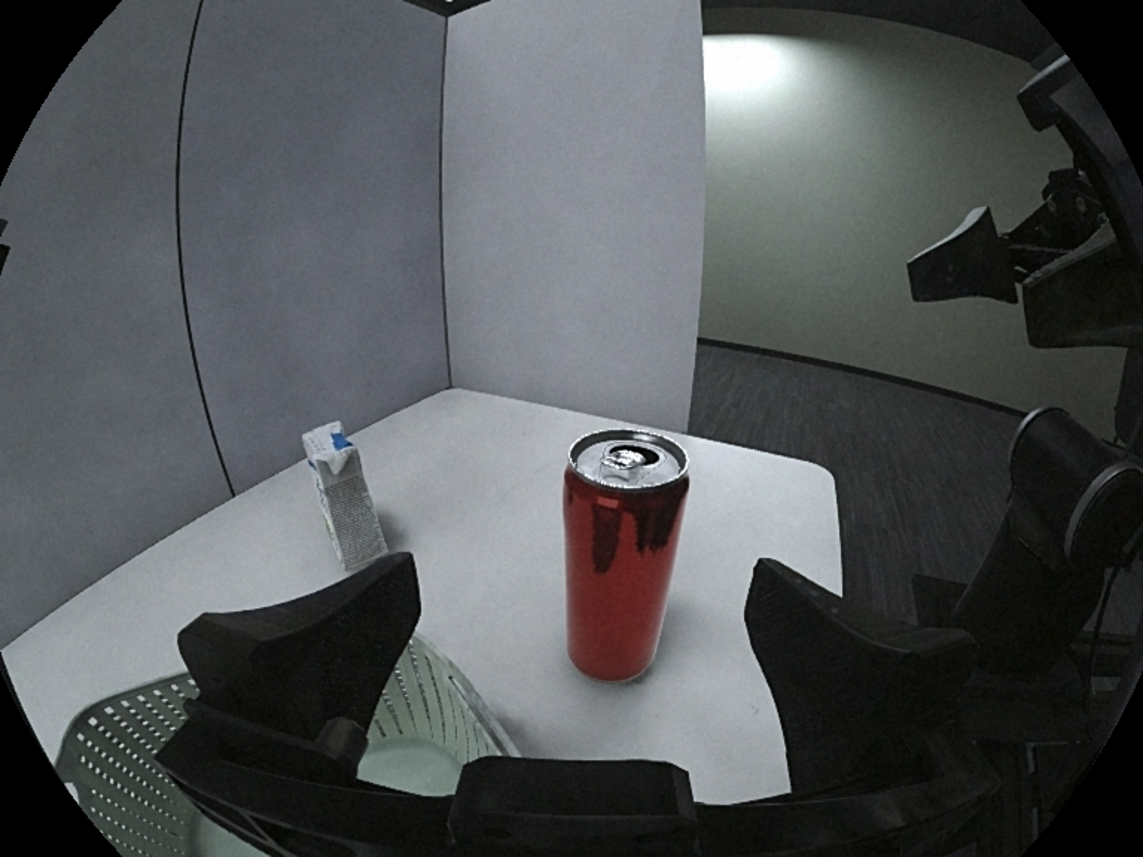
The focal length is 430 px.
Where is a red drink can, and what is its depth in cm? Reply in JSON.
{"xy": [602, 494], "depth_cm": 17.0}
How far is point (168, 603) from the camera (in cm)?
23.3
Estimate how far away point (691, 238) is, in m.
0.454
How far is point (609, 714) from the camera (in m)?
0.208
